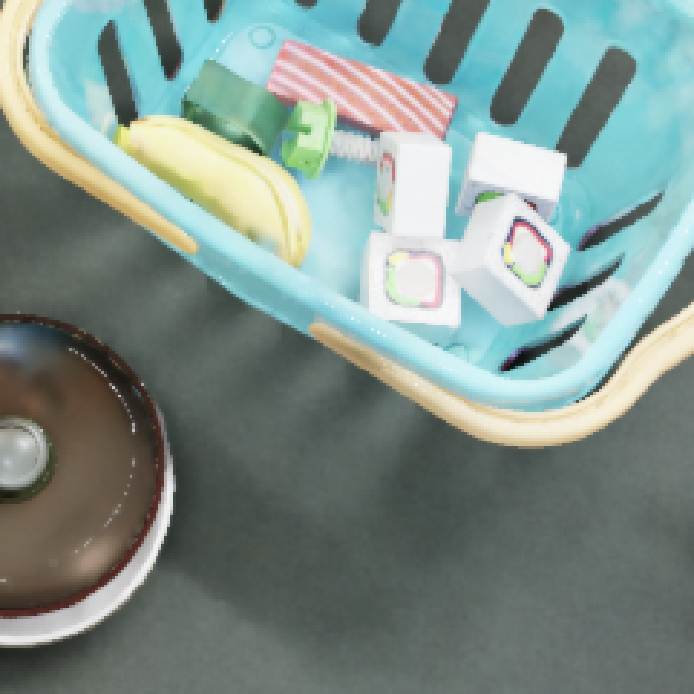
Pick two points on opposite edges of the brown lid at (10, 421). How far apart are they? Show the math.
Actual span ≈ 11.3 cm
Edges: (10, 314), (10, 619)
Span in pixels = 619 - 314 = 305 px
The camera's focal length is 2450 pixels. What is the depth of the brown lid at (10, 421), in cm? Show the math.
Distance from the camera = focal length · actual span / span in pixels = 2450 · 11.3 / 305 = 90.8 cm
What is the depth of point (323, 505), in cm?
95.2
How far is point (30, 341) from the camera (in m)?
0.91
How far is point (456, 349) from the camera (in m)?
0.98
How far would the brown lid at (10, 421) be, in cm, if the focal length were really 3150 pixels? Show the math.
Distance from the camera = focal length · actual span / span in pixels = 3150 · 11.3 / 305 = 116.7 cm
